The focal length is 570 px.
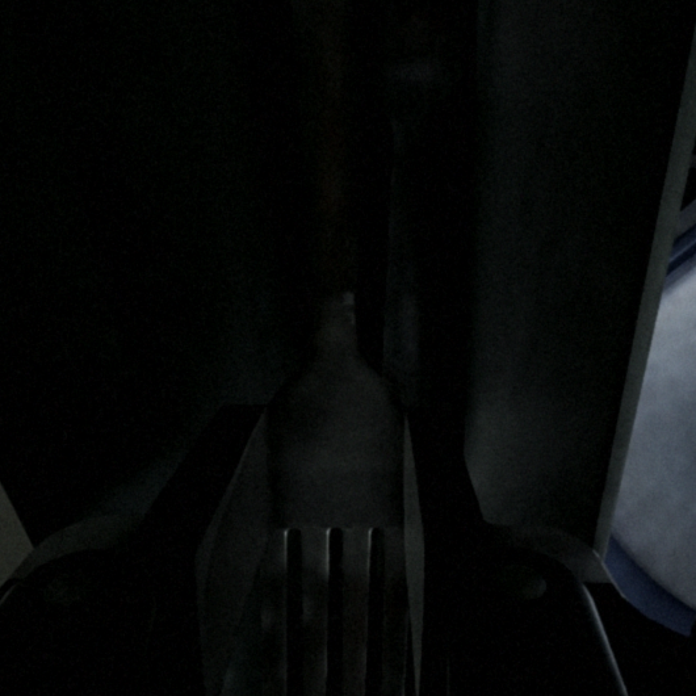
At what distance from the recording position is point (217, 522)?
2.53 inches

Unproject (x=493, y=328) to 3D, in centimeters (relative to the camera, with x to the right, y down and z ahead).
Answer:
(3.0, -0.4, 11.7)

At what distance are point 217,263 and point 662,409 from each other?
126mm

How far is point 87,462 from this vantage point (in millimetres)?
80

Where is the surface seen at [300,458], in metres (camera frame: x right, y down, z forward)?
(-0.008, 0.018, 0.094)

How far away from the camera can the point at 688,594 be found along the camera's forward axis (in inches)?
6.23

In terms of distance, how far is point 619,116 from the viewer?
48 mm

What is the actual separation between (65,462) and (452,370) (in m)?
0.116

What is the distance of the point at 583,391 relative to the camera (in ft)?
0.199

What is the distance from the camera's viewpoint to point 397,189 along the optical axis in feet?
0.436

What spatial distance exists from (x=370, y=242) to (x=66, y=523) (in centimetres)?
10.1

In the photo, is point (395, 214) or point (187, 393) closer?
point (187, 393)

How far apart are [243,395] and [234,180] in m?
0.048

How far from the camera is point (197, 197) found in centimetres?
10.7

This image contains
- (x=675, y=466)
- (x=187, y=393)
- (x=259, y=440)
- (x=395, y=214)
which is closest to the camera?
(x=259, y=440)

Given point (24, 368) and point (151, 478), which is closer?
point (24, 368)

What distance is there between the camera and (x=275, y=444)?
93 mm
